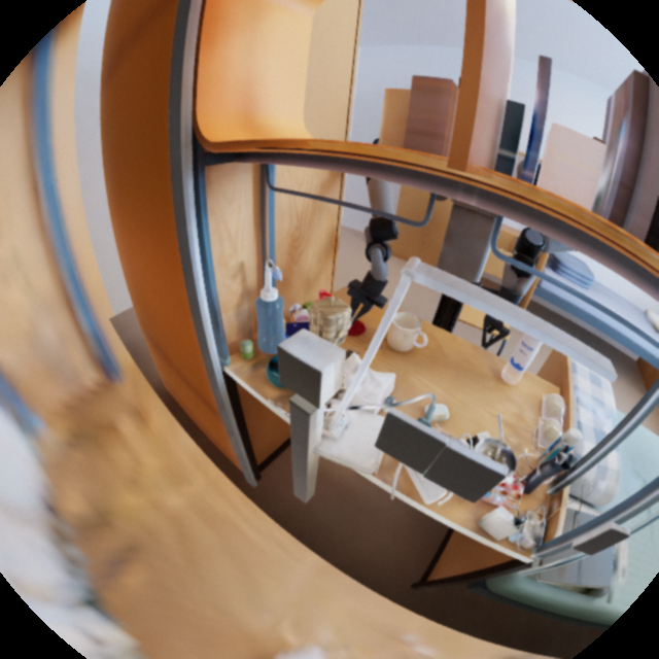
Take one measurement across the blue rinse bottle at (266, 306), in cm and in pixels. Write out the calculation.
Actual size ≈ 6.7 cm
Edges: (255, 307), (284, 306)
Size in the image = √((284 - 255)² + (307 - 306)²) = 29 px
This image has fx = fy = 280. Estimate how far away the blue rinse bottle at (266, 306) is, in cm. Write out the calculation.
Distance from the camera = focal length × actual size / size in the image = 280 × 6.7 / 29 = 64.7 cm
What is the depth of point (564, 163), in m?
0.17
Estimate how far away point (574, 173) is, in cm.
16.6
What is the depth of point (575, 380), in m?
0.73
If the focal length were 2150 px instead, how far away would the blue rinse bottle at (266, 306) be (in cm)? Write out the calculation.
Distance from the camera = focal length × actual size / size in the image = 2150 × 6.7 / 29 = 496.7 cm
